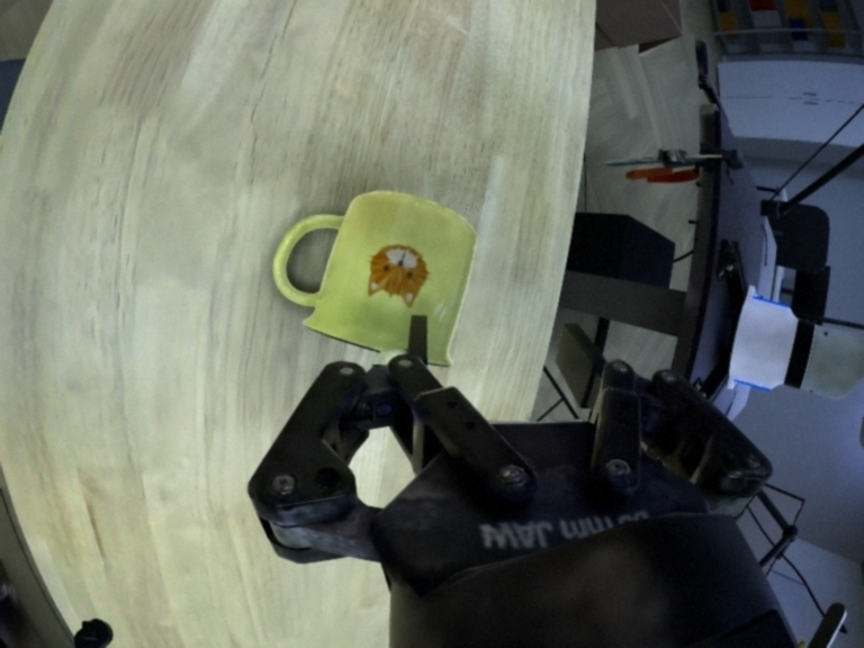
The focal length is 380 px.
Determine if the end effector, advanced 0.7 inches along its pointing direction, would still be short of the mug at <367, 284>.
Yes
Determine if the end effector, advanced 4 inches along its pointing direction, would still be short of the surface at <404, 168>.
Yes
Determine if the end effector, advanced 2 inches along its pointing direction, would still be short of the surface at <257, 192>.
Yes
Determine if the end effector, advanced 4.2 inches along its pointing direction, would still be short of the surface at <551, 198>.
Yes
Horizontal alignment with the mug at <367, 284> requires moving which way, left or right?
Left
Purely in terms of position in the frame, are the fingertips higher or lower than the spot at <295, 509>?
Higher
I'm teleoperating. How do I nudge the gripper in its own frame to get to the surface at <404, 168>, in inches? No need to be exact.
Left: 2 inches, up: 3 inches, forward: 6 inches
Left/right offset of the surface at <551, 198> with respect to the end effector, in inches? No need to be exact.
Right: 4 inches
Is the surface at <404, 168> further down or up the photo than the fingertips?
Up
